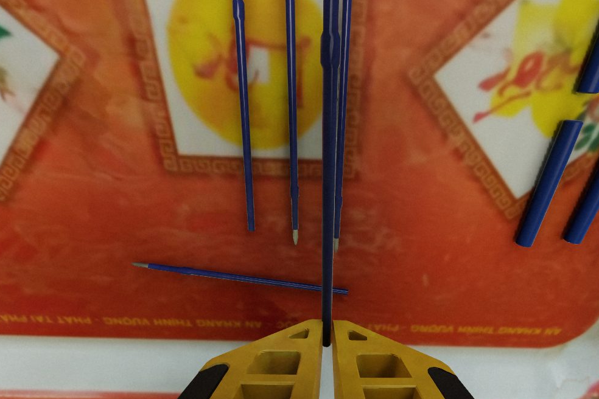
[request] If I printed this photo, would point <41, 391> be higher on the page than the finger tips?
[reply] No.
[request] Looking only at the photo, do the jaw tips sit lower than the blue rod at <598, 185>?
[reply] Yes.
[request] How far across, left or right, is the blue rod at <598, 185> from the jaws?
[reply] Right 114 millimeters.
